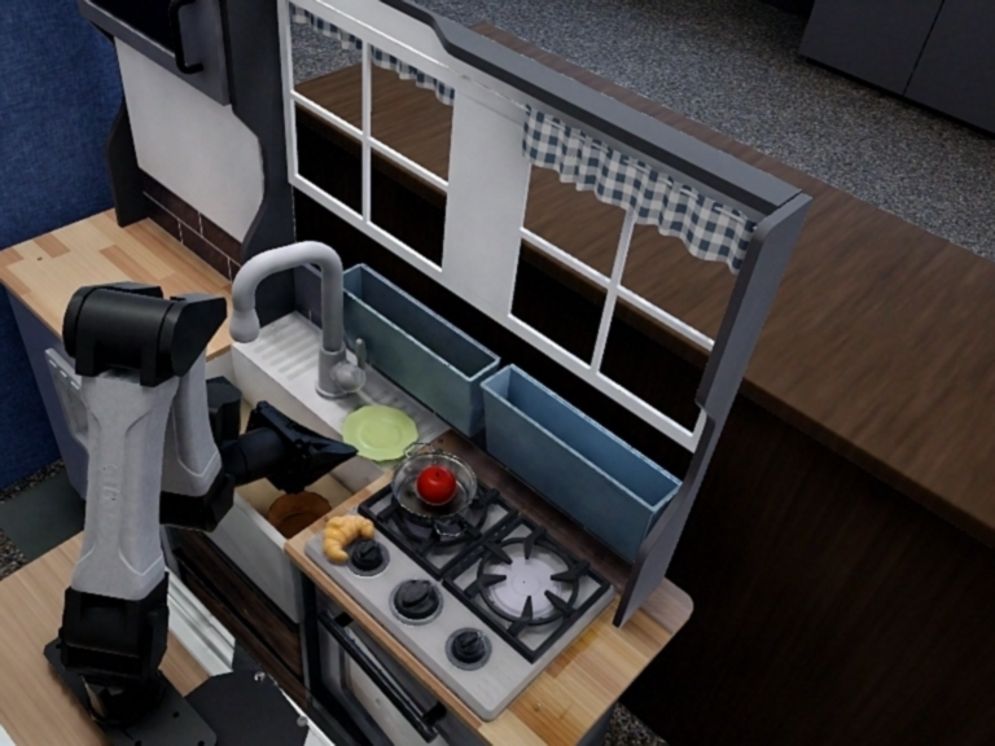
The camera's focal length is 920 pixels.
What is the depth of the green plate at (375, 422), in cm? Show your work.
Actual span ≈ 9.7 cm
Edges: (342, 433), (418, 433)
Span in the image = 418 - 342 = 76 px
Depth = focal length * actual span / span in the image = 920 * 9.7 / 76 = 117.4 cm
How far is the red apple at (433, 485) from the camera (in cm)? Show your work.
Actual span ≈ 4.7 cm
Edges: (416, 485), (457, 485)
Span in the image = 457 - 416 = 41 px
Depth = focal length * actual span / span in the image = 920 * 4.7 / 41 = 105.5 cm
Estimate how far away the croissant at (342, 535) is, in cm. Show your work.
Actual span ≈ 6.0 cm
Edges: (323, 551), (364, 517)
Span in the image = sqrt((364 - 323)^2 + (551 - 517)^2) = 53 px
Depth = focal length * actual span / span in the image = 920 * 6.0 / 53 = 104.2 cm
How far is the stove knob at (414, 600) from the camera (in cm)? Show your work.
Actual span ≈ 4.9 cm
Edges: (393, 600), (439, 600)
Span in the image = 439 - 393 = 46 px
Depth = focal length * actual span / span in the image = 920 * 4.9 / 46 = 98.0 cm
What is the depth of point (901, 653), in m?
1.045
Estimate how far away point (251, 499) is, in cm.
121.0
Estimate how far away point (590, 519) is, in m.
1.030
